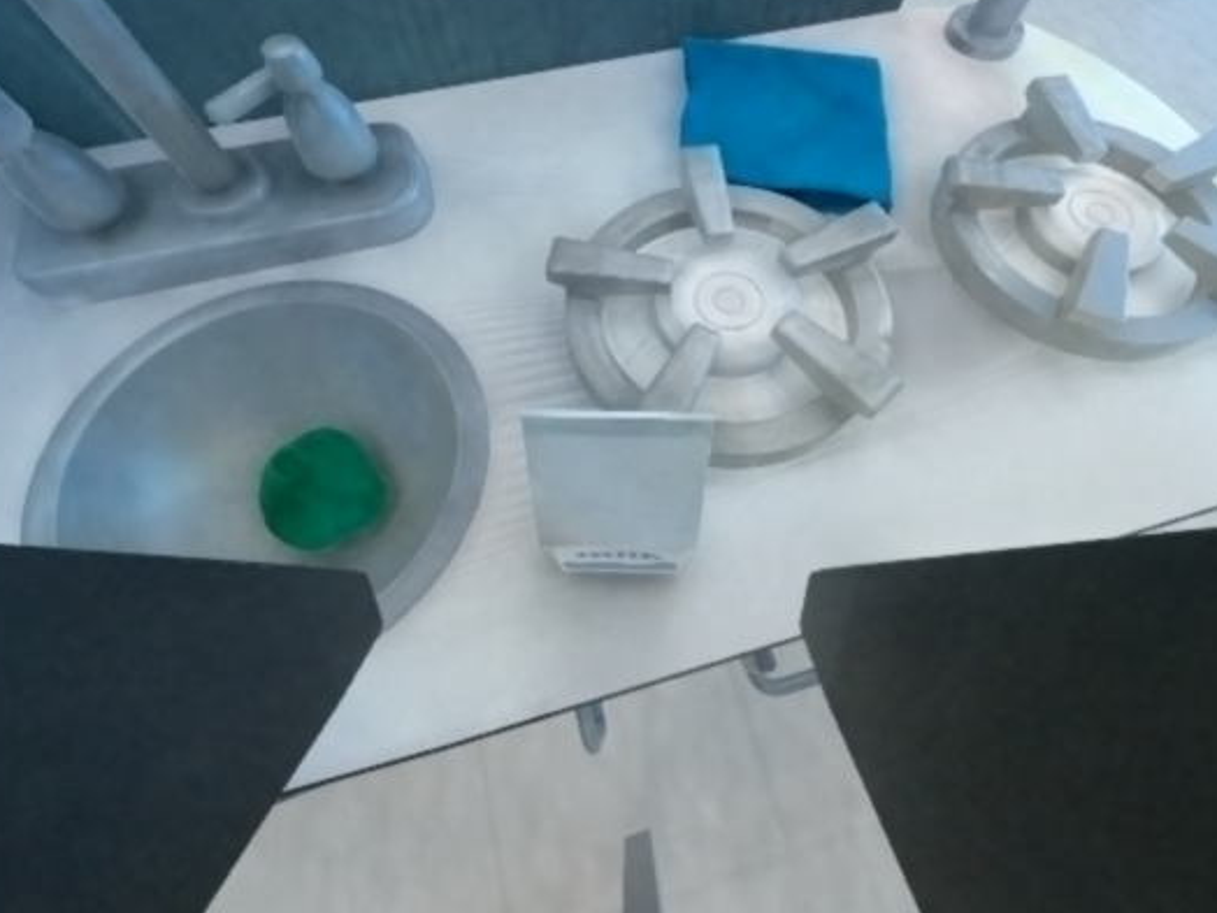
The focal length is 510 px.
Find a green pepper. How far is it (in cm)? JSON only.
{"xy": [317, 475], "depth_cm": 21.5}
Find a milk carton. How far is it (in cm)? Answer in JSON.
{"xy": [625, 475], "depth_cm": 11.1}
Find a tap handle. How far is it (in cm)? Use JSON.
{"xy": [333, 149], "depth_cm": 20.0}
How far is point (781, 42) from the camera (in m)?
0.28
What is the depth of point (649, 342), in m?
0.20
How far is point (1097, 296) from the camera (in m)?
0.19
